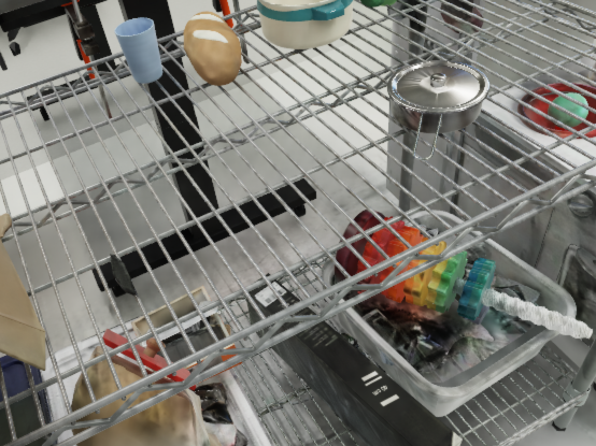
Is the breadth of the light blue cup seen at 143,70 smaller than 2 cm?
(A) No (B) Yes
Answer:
(A)
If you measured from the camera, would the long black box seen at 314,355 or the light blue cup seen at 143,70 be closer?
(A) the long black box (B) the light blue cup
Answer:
(B)
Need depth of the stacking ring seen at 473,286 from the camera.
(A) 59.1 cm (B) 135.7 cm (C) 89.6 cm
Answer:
(C)
